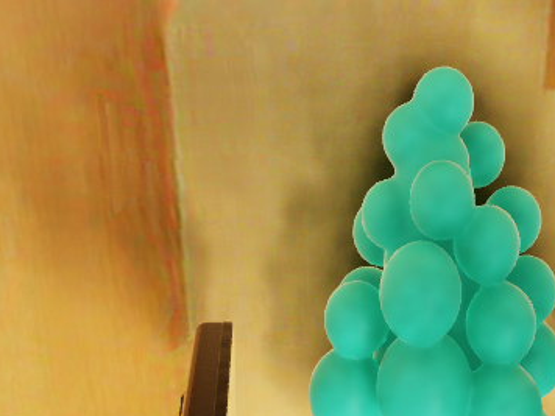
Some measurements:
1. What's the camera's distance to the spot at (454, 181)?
approximately 14.3cm
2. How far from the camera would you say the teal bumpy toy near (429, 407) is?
approximately 14.3cm
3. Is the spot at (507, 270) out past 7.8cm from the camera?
yes
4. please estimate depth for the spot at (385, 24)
approximately 15.5cm
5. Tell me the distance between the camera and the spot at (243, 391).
approximately 19.0cm
